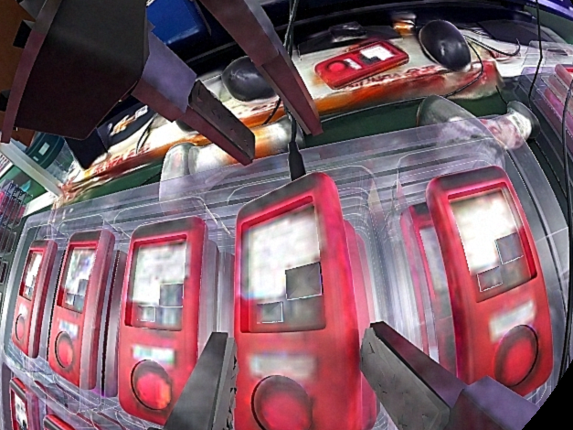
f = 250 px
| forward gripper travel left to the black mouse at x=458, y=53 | 4.8 inches |
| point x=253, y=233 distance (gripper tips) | 2.4 inches |
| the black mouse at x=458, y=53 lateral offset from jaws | 8.6 inches to the right |
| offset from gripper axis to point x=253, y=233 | 0.5 inches to the left, 1.1 inches up |
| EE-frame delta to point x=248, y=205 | 0.6 inches to the left, 1.6 inches up, 2.2 inches forward |
